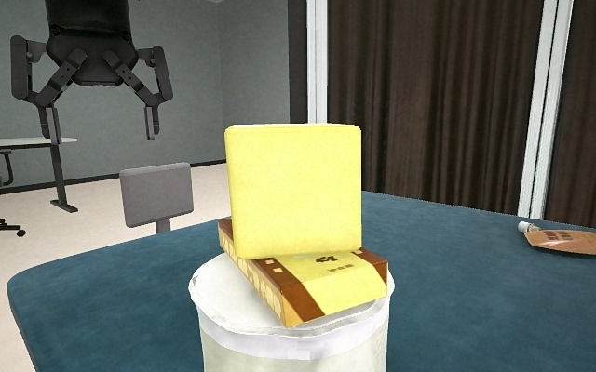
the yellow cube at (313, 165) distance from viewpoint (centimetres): 18.0
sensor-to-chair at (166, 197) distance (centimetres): 123.7
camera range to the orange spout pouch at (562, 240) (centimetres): 48.1
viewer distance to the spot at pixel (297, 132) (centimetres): 17.6
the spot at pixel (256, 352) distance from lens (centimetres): 17.4
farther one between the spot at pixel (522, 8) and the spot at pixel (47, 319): spot at pixel (522, 8)
